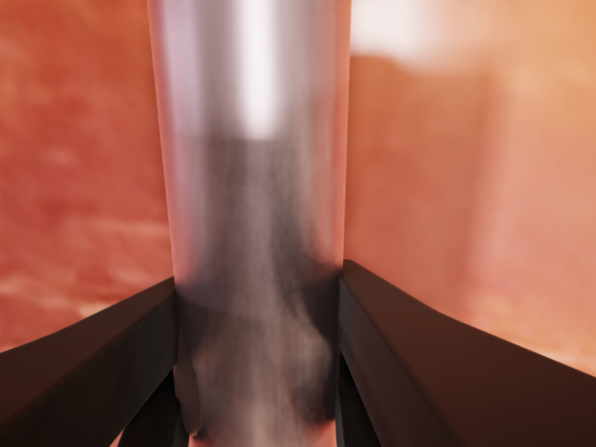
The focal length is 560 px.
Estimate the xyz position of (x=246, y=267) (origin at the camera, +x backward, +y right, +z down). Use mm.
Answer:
(-64, -6, 5)

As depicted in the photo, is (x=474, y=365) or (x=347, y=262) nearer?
(x=474, y=365)

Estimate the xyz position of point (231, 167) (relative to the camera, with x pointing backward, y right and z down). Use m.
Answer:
(-0.059, -0.007, -0.006)

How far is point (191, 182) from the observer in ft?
0.204

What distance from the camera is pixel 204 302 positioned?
0.068m

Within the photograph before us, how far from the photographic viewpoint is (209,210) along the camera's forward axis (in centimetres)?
6.2

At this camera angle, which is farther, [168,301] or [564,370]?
[168,301]

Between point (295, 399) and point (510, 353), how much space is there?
0.038m

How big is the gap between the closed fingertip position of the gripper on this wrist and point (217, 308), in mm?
23

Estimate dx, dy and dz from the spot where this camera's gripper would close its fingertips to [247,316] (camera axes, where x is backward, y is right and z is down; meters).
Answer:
(0.022, -0.001, -0.002)

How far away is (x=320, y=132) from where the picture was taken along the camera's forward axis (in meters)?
0.061

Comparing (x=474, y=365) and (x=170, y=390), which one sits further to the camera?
(x=170, y=390)

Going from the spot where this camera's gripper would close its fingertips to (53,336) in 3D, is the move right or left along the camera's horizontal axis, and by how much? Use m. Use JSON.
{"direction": "left", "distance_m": 0.018}

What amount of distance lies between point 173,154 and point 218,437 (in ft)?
0.127

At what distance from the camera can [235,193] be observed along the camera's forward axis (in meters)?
0.061

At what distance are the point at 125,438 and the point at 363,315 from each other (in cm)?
3.9

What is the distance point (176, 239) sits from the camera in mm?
68

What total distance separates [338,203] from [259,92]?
0.058 feet

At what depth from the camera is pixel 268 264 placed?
0.064 m

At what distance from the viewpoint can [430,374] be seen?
36mm

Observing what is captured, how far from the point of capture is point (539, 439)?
0.090 ft

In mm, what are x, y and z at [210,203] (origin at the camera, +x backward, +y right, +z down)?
(-62, -10, -2)

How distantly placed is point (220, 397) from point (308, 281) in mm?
20
